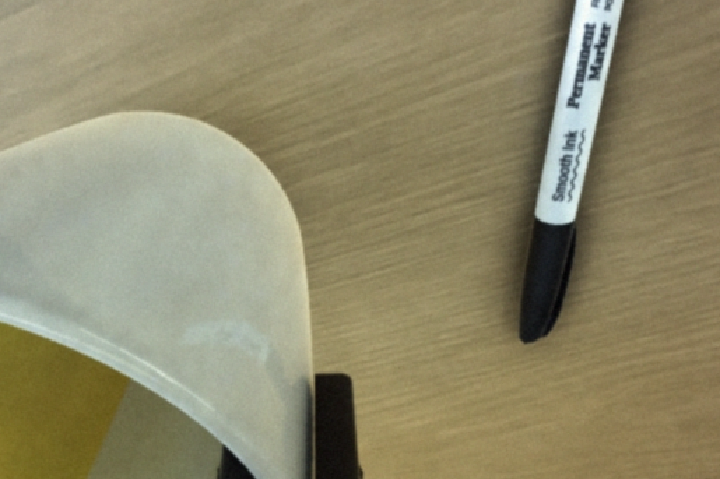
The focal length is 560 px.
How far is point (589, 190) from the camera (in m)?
0.185
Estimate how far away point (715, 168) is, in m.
0.176
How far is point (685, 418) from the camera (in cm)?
24.2
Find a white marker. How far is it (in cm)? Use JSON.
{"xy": [573, 134], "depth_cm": 16.2}
